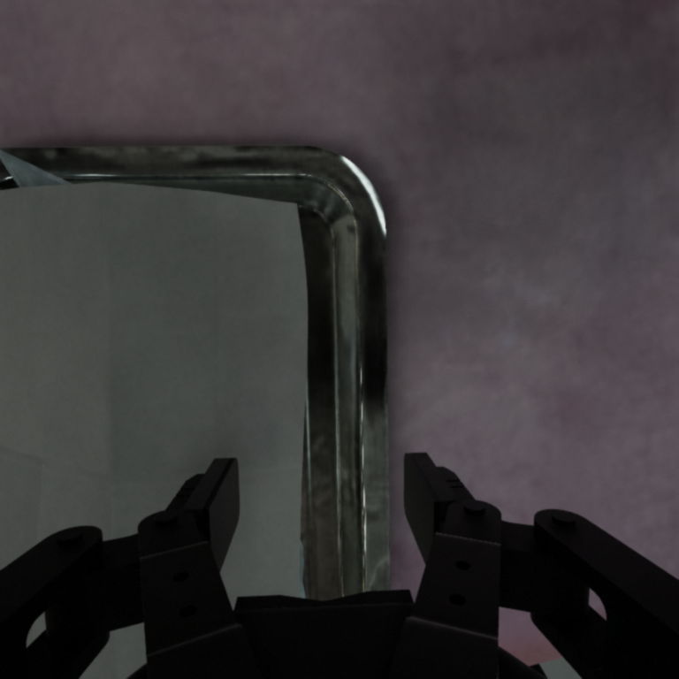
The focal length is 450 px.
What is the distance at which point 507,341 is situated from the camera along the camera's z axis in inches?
8.72

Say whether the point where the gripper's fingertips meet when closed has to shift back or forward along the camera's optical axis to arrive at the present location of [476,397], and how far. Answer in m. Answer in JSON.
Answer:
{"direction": "forward", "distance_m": 0.077}

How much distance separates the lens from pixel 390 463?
0.23 m

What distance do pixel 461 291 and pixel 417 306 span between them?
0.89 inches

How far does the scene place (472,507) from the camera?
105 mm

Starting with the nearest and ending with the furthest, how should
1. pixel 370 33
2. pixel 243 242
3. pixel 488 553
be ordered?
pixel 488 553
pixel 243 242
pixel 370 33

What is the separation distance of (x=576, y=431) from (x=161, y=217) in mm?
216

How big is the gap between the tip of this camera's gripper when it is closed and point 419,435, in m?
0.09

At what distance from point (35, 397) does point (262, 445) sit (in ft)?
0.30

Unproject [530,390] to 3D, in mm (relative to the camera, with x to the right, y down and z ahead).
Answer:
(95, 25, 225)

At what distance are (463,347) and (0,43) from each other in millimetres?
249

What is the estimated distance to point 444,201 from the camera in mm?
213

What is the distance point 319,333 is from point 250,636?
0.15 meters

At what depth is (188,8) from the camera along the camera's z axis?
0.651 ft

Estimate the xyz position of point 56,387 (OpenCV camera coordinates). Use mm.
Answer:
(-110, 19, 174)

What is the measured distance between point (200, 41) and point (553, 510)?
0.745ft

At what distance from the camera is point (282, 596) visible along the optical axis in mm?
80

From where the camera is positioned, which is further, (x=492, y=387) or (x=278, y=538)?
(x=492, y=387)

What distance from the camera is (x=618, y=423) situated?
9.01 inches

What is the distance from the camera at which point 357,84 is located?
205 mm

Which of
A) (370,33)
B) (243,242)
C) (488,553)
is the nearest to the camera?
(488,553)

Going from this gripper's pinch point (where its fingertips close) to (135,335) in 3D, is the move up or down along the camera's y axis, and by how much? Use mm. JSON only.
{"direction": "up", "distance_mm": 50}

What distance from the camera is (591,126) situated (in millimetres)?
213

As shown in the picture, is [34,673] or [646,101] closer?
[34,673]

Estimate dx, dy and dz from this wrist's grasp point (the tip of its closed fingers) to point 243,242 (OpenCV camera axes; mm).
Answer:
(-31, -85, 26)

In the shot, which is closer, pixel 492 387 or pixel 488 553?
pixel 488 553

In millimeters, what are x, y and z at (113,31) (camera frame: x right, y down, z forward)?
(-100, -136, 198)
